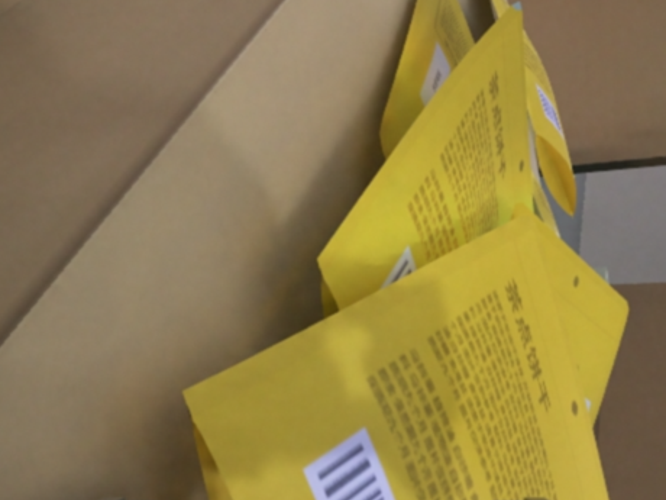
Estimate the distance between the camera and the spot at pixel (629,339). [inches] The distance from the camera to the spot at pixel (629,339) is 45.6 inches.
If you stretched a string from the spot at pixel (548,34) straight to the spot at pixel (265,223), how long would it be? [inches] In the real scene, the spot at pixel (548,34) and the spot at pixel (265,223) are separated by 40.0 inches, point to point.
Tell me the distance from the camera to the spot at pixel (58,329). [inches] Measured from the camera, the spot at pixel (58,329) is 6.9 inches away.
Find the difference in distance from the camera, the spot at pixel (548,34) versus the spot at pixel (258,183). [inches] The spot at pixel (548,34) is farther from the camera than the spot at pixel (258,183) by 35.9 inches.
